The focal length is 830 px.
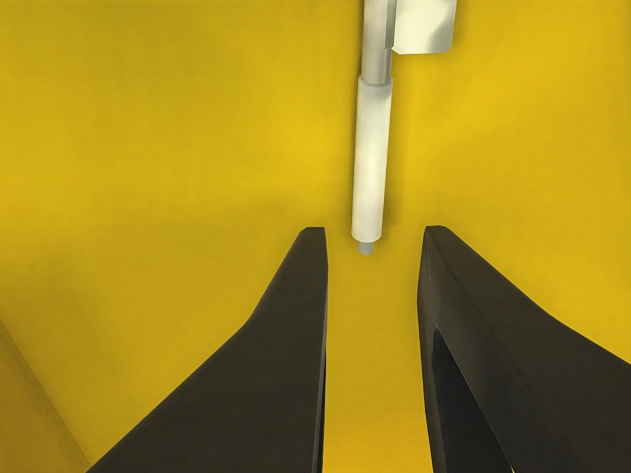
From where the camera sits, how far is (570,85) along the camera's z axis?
4.83 inches

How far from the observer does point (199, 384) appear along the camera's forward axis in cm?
6.9

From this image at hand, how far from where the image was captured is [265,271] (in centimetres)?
14.4

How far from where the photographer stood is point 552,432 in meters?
0.063

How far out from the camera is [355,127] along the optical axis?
4.99 inches

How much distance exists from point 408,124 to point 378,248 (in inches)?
0.97

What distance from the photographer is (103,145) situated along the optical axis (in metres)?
0.128

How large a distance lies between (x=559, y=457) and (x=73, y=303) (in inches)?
4.20

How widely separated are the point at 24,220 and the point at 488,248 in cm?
7.8

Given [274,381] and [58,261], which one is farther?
[58,261]

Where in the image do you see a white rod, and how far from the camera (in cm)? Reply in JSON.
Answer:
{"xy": [405, 18], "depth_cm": 11.2}

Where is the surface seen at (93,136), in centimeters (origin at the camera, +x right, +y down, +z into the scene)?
(-3.4, -1.5, 12.7)

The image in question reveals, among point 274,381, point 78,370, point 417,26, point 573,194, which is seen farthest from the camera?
point 78,370

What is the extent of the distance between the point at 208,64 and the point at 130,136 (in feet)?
0.058

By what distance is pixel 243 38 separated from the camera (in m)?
0.117

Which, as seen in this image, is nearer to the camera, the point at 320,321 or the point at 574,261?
the point at 320,321

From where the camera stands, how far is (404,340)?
0.509 feet

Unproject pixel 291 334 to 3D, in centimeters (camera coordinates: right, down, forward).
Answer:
(-0.2, 0.9, 7.8)
